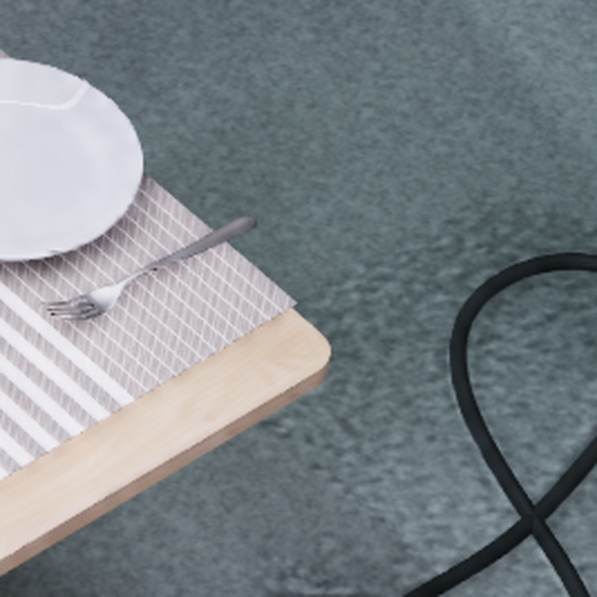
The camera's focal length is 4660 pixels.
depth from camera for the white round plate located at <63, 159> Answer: 338 centimetres
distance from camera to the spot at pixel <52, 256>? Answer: 332 centimetres
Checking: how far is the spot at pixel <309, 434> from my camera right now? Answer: 405 centimetres
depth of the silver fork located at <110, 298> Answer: 329 centimetres
